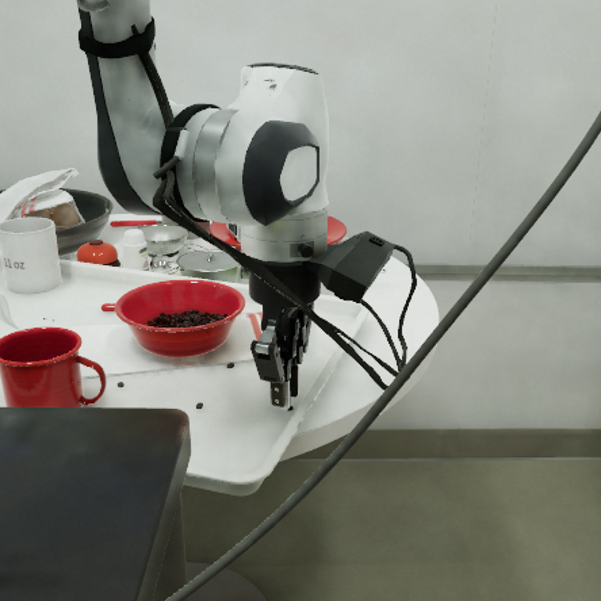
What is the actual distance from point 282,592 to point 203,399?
2.813 feet

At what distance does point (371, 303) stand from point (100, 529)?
2.537 feet

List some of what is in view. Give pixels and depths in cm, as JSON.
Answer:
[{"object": "red mug", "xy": [31, 355], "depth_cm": 83.9}, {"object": "white mug", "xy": [23, 275], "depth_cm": 111.6}]

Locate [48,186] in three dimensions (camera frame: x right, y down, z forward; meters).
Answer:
(-0.449, -0.203, 1.349)

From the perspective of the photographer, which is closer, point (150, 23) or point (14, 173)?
point (150, 23)

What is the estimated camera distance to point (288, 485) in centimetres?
187.6

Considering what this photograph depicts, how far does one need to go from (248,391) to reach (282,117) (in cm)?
35.6

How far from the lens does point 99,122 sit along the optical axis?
0.628 metres

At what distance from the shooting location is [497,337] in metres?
1.829

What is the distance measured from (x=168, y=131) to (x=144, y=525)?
33.3cm

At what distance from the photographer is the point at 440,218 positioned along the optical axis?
1.700 m

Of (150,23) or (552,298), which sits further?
(552,298)

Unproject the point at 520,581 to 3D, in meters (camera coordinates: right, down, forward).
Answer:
(0.481, 0.614, 1.560)

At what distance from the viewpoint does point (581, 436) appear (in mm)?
1943

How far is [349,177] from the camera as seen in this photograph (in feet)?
5.455

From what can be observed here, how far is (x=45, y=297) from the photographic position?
3.679ft

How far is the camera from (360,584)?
155.7 centimetres

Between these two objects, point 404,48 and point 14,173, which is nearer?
point 404,48
